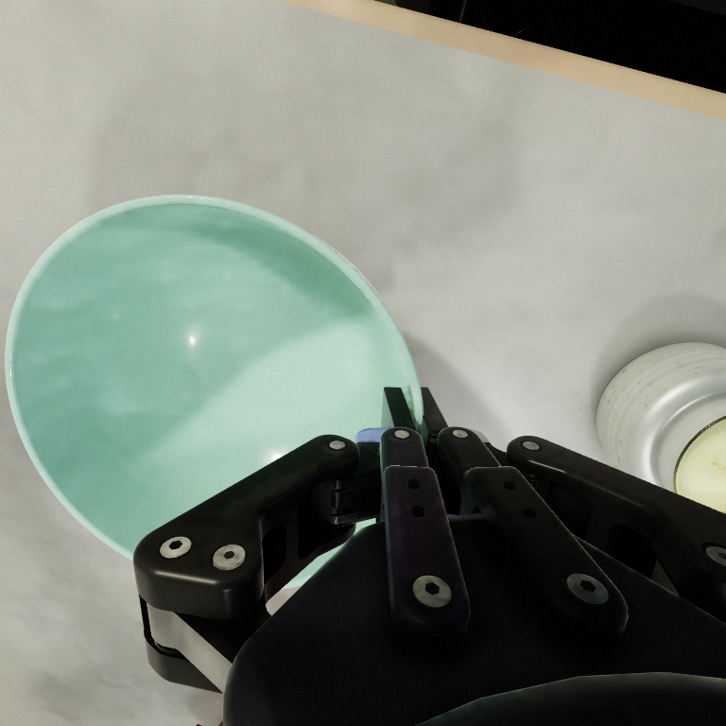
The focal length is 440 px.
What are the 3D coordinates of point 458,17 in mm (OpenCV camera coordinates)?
(51, -184, 237)

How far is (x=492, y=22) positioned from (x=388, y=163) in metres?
0.230

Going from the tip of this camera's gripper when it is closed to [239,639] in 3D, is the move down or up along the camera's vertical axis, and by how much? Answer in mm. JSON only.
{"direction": "down", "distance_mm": 27}

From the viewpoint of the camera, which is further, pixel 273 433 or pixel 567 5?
pixel 567 5

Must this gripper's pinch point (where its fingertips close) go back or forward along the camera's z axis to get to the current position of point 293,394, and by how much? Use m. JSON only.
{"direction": "forward", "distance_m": 0.052}

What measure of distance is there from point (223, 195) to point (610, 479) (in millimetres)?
216

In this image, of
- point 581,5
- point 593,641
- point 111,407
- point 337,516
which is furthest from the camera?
point 581,5

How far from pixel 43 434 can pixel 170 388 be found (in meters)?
0.056

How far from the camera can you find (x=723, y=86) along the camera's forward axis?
0.341 m

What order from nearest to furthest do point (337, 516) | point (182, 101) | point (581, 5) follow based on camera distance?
point (337, 516) → point (182, 101) → point (581, 5)

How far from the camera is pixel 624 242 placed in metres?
0.215

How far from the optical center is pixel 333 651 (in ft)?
0.213

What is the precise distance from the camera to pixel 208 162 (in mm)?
228

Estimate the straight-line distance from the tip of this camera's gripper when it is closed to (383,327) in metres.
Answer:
0.034

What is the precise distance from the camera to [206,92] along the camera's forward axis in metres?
0.218

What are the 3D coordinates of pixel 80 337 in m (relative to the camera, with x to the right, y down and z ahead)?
(-0.115, -0.011, 0.180)

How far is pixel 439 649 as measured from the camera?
64 millimetres

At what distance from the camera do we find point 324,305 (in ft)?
0.652

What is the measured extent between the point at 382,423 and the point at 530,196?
5.33 inches

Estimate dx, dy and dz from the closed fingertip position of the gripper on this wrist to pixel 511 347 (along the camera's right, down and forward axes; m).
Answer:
(0.063, -0.027, 0.067)

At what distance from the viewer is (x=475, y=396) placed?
0.248 m

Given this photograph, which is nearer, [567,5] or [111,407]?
[111,407]

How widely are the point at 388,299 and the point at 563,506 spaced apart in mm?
144

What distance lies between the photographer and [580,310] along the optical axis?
0.746 feet

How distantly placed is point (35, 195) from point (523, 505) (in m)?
0.290

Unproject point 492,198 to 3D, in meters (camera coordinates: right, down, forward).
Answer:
(0.064, -0.080, 0.217)

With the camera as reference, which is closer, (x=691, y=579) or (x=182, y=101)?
(x=691, y=579)
